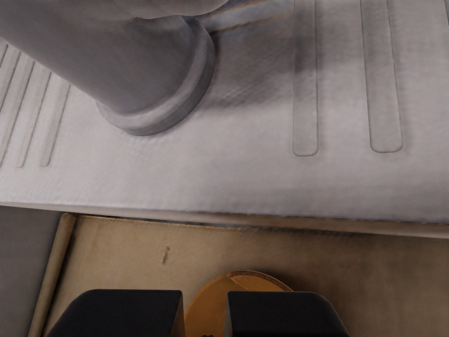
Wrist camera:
(1) Operator check: the spot at 5,306 left or right of TCP?
Solution: left
(2) Quick one: lateral offset from the jaws to the spot at 182,240?
Solution: 2.0 centimeters to the left
(3) Distance from the jaw tips to the spot at 31,134 along the approach axis?
Solution: about 1.1 centimeters
(4) For alignment with the spot at 31,134, how should the TCP move across and up or down in its own frame?
Solution: 8.2 centimeters to the left, then 11.4 centimeters up
(5) In the tool frame, what's the up-or-down component of the offset to the spot at 182,240 from the tool axis?
Solution: 3.1 centimeters up
(6) how far in front of the tool tip is the spot at 182,240, along the approach
Solution: about 5.5 centimeters
